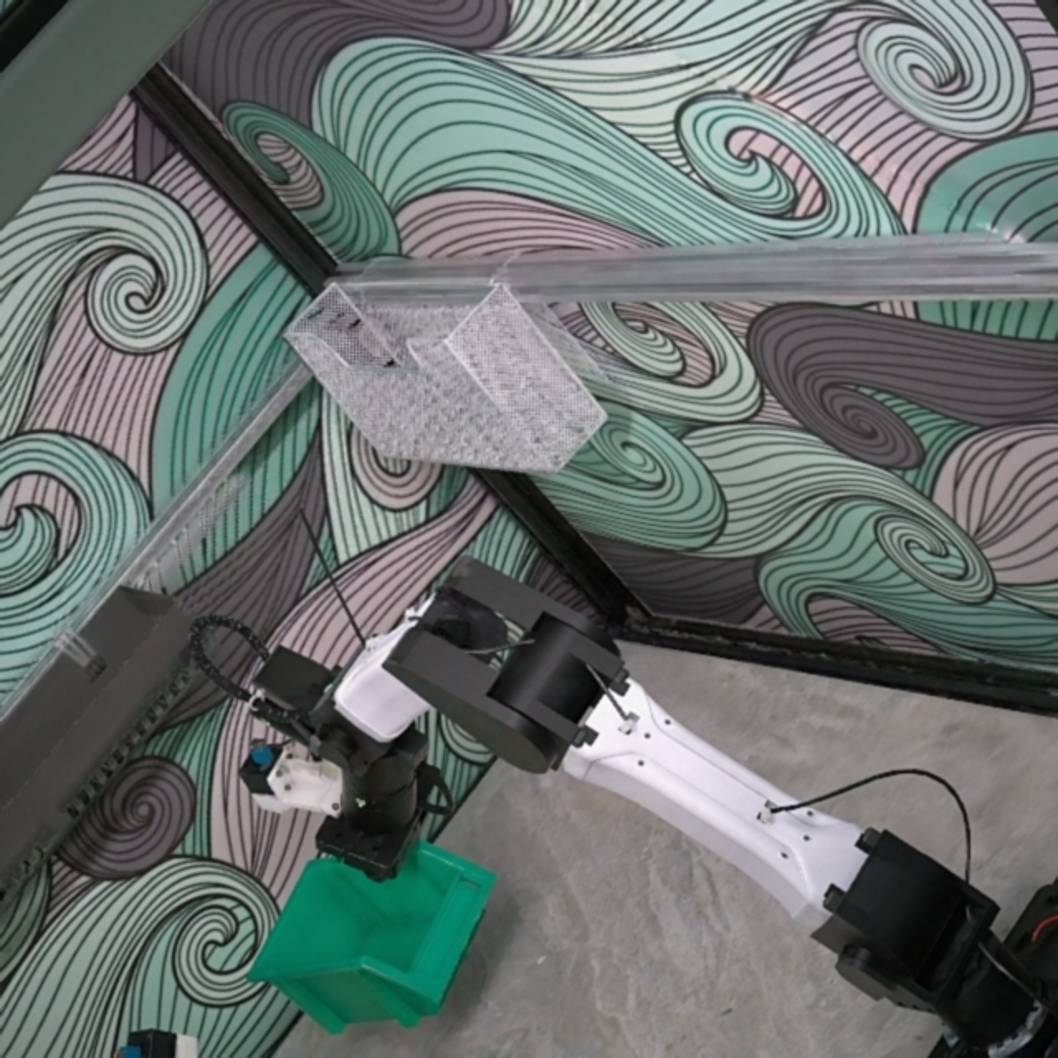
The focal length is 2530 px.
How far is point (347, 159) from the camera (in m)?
2.015
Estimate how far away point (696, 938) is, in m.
1.918
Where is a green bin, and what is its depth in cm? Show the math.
Location: (338, 926)
Edges: (325, 1029), (420, 839)
Span in pixels = sqrt((420 - 325)**2 + (1029 - 839)**2) = 212 px
True span ~ 17.4 cm
Distance from the camera = focal length * true span / span in pixels = 2530 * 17.4 / 212 = 207.7 cm
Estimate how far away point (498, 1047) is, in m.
1.984
